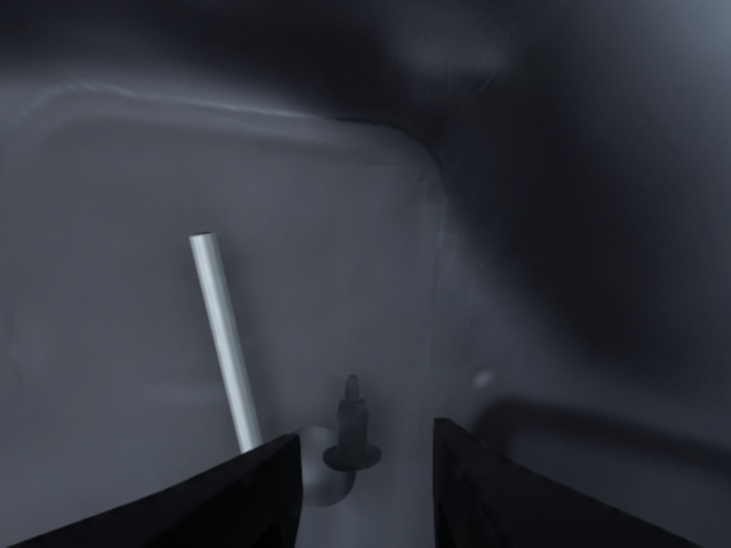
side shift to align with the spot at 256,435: 0.022 m left
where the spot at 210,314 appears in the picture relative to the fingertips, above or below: above
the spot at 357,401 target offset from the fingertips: 0.002 m left, 0.007 m up, 0.008 m forward
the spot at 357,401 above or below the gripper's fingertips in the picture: above
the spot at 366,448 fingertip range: 0.006 m
